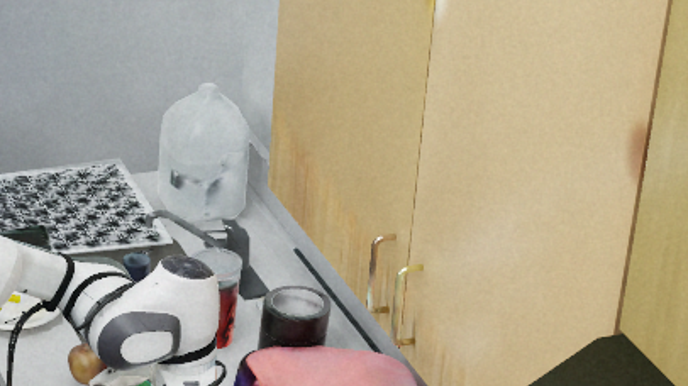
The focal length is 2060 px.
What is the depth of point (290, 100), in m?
2.737
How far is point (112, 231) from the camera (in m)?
3.745
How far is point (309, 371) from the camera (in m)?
3.297
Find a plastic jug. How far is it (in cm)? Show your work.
Pixel: (219, 153)
Edge pixels: (203, 82), (203, 223)
Span in the image = 223 - 82 = 141 px
Actual span ≈ 26.1 cm
Depth = focal length · actual span / span in the image = 2060 · 26.1 / 141 = 381.3 cm
